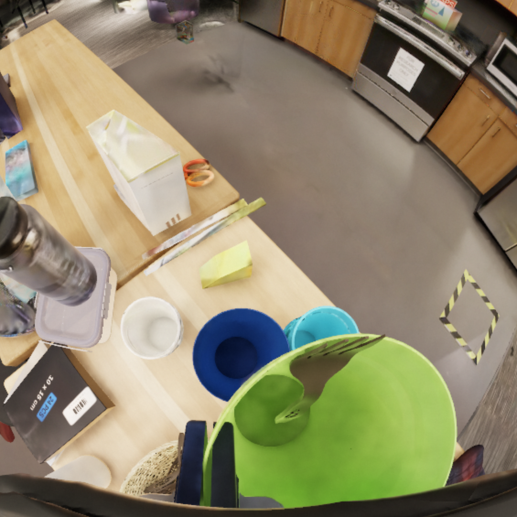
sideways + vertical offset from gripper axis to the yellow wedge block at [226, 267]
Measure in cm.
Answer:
Right by 0.6 cm, down by 7.7 cm.
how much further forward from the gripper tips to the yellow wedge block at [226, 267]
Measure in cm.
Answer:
35.0 cm.
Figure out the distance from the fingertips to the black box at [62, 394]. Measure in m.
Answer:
0.408 m.
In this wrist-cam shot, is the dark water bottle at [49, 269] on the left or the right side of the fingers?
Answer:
Left.
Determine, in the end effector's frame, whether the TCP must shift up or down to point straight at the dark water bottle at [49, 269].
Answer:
Down.
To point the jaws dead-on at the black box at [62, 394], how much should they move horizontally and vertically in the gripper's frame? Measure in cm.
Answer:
Left by 24.9 cm, down by 24.4 cm.
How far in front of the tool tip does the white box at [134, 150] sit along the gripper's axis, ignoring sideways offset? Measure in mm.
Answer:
306 mm.
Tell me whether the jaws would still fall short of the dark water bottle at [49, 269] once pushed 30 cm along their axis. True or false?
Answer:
False.
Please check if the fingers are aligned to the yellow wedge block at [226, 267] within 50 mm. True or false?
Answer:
False.
